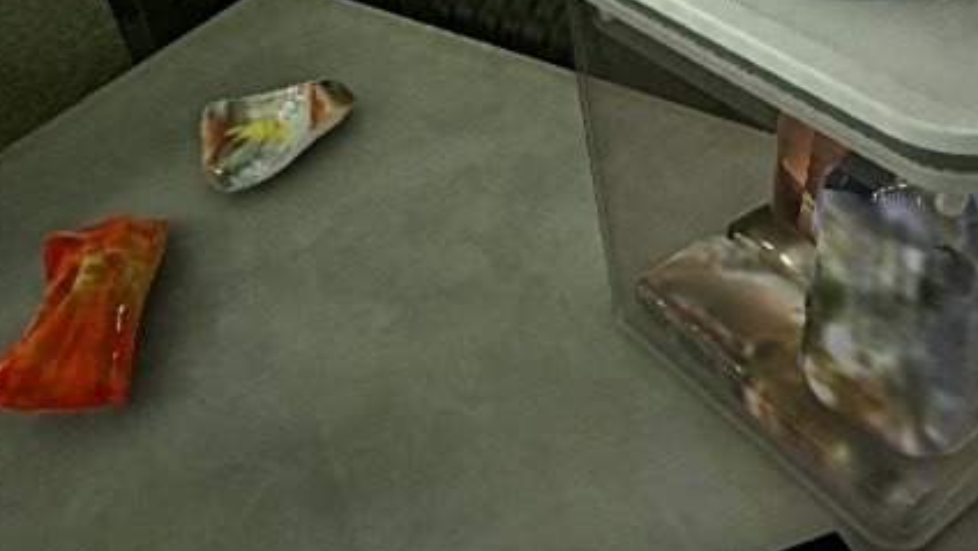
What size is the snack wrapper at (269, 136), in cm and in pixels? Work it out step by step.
Physical size ≈ 6.2 cm
Opposite edges: (203, 150), (336, 122)
Size in pixels = √((336 − 203)² + (150 − 122)²) = 136 px
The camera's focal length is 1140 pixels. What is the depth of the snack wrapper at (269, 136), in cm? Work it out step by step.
Distance from the camera = focal length × physical size / size in pixels = 1140 × 6.2 / 136 = 52.0 cm
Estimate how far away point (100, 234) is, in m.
0.465
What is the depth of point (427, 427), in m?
0.396
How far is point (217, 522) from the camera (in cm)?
37.6
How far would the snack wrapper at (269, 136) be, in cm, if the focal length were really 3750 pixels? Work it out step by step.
Distance from the camera = focal length × physical size / size in pixels = 3750 × 6.2 / 136 = 171.0 cm
